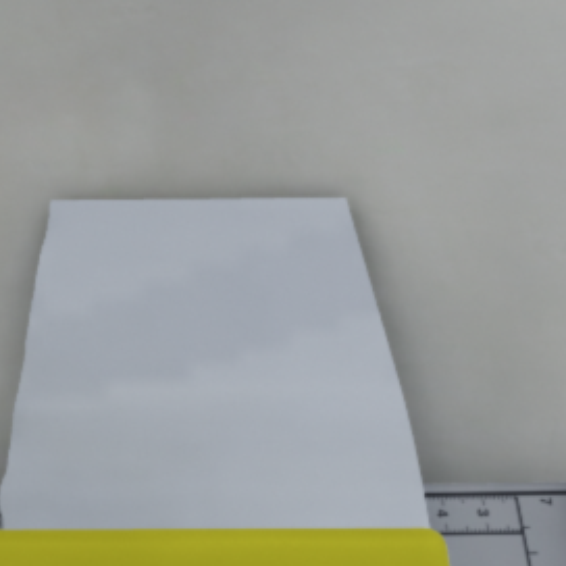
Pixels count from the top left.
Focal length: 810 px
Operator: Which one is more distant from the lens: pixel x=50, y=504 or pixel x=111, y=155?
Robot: pixel x=111, y=155
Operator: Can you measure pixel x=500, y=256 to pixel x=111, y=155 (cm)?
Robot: 14.4
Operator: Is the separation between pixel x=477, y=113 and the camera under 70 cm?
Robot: Yep
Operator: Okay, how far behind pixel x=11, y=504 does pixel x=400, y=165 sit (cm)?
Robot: 13.0
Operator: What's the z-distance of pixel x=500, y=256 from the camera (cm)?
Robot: 29.8
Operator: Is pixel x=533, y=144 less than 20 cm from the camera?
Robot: Nope
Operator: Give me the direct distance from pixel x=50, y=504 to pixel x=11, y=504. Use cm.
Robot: 1.0
